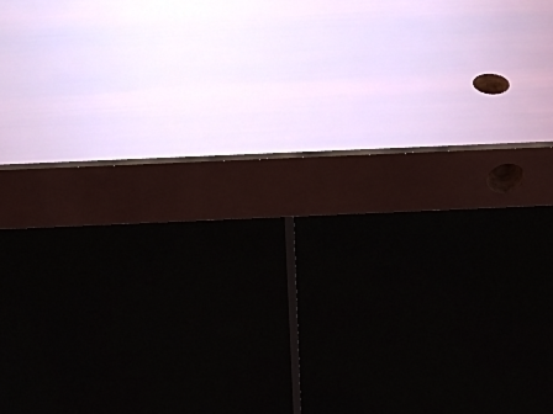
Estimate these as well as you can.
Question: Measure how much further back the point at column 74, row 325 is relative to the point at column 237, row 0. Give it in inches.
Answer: Roughly 10.0 in.

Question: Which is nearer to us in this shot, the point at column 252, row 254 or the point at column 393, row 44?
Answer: The point at column 393, row 44.

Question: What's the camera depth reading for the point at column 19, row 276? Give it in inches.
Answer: Roughly 18.9 in.

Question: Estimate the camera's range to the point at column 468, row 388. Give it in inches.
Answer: Roughly 20.7 in.

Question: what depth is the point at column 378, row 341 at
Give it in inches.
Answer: Roughly 19.8 in.

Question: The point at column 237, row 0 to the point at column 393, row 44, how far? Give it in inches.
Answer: Roughly 1.7 in.

